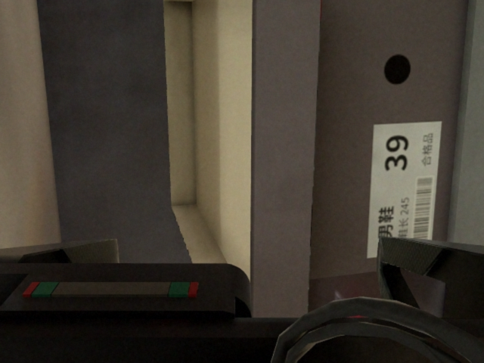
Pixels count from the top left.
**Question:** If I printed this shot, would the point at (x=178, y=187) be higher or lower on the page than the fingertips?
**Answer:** Higher

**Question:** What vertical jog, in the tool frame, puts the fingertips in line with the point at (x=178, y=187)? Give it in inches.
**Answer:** Down by 3.4 in

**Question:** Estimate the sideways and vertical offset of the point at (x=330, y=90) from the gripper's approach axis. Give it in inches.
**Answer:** Right by 1.9 in, up by 1.9 in

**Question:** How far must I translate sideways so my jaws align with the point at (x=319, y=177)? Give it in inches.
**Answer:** Right by 1.7 in

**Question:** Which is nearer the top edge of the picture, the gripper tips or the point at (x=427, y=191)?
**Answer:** The point at (x=427, y=191)

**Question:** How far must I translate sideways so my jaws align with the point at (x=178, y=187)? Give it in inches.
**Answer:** Left by 2.9 in

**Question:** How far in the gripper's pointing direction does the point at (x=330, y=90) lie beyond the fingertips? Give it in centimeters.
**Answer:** Roughly 11.6 cm

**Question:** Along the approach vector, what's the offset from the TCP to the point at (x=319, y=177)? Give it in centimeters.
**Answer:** Roughly 11.2 cm

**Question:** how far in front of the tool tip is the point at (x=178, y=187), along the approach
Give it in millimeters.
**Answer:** Roughly 367 mm

